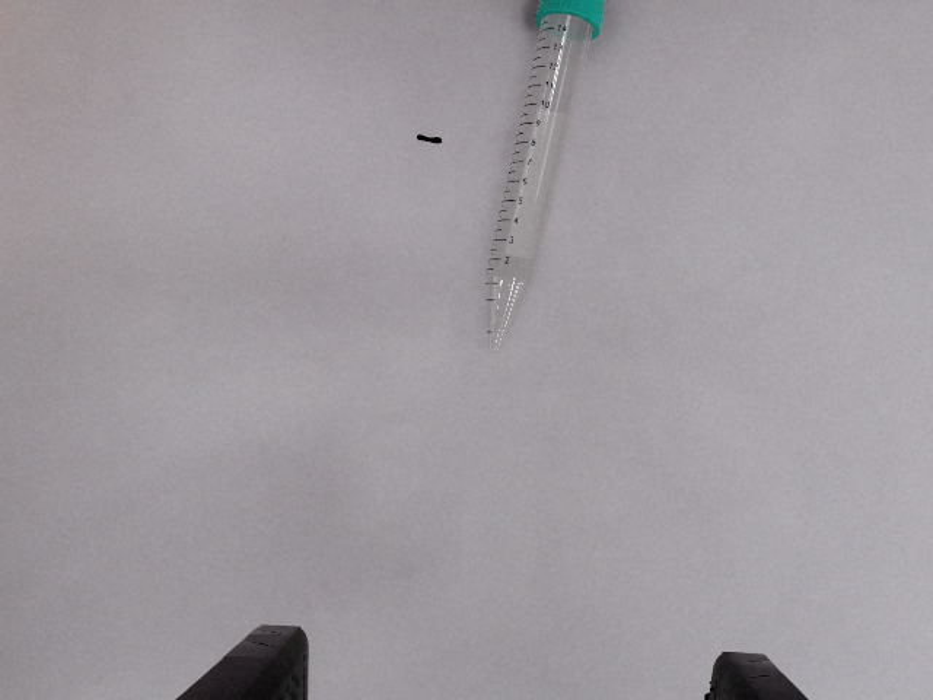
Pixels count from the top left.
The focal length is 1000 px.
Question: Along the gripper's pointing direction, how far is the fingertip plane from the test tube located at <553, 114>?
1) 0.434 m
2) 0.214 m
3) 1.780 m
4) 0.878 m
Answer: 2

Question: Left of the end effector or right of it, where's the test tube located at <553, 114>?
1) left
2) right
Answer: 2

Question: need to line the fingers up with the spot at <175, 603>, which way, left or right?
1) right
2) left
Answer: 2

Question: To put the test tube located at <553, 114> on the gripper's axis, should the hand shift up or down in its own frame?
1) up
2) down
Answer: 1

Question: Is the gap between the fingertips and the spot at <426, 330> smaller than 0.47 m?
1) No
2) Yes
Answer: 2

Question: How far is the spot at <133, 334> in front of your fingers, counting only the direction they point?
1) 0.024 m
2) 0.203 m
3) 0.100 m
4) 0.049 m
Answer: 2

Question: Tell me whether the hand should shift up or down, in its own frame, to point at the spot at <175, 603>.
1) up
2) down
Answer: 2

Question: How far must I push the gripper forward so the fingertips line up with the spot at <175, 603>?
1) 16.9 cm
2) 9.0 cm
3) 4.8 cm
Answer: 1

